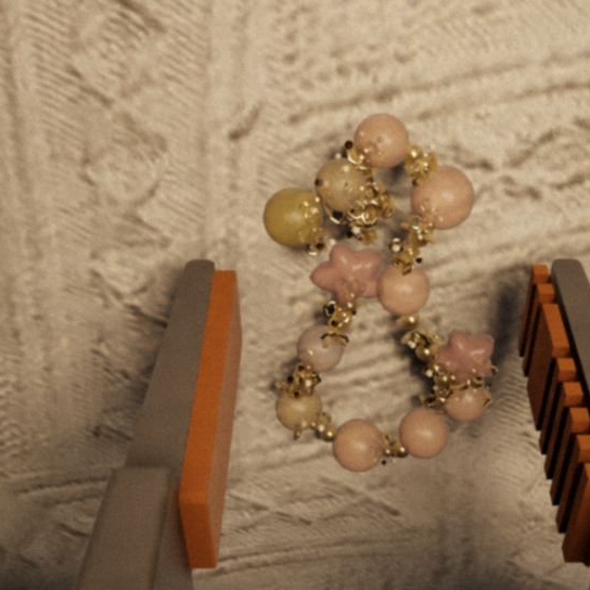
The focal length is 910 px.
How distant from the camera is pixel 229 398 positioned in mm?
120

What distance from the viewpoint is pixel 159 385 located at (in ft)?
0.36

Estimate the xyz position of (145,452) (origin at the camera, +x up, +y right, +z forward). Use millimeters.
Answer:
(-17, -17, 103)

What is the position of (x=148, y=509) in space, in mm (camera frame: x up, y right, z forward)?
(-21, -14, 92)

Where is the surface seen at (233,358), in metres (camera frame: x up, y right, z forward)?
(-0.009, -0.008, 0.125)

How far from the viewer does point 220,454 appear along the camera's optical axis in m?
0.11

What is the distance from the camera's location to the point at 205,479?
10.1cm

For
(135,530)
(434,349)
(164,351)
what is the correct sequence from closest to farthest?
1. (135,530)
2. (164,351)
3. (434,349)

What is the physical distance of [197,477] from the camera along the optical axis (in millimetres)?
101

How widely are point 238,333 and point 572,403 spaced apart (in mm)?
47

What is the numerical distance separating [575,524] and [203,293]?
0.06m

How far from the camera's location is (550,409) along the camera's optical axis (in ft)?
0.38

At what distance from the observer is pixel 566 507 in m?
0.11

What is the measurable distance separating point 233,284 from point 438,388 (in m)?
0.04

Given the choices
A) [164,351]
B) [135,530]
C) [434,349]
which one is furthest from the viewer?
[434,349]

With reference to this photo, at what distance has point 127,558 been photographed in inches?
3.47

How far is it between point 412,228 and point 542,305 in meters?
0.02

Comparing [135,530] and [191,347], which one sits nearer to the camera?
[135,530]

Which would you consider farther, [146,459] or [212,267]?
[212,267]

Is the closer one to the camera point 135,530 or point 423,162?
point 135,530

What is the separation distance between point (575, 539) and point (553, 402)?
17 mm

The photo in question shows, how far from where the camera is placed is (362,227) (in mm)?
132
